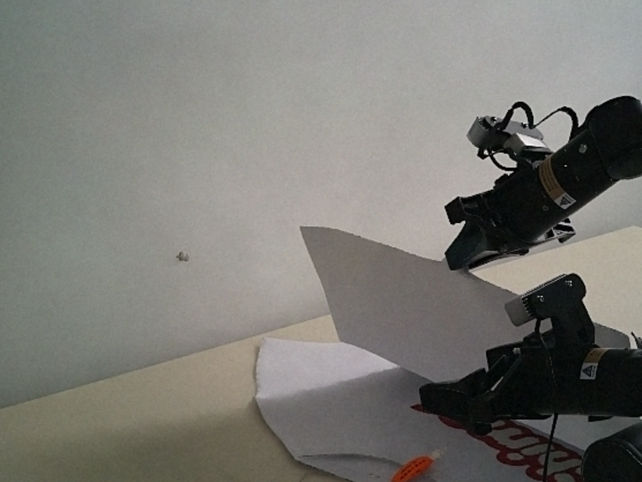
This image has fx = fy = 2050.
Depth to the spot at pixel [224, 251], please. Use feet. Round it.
8 ft

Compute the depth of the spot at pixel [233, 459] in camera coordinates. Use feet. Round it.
7 ft

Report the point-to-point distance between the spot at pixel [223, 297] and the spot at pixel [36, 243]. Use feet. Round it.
1 ft

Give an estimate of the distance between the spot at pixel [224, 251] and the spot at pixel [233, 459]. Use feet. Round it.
1 ft

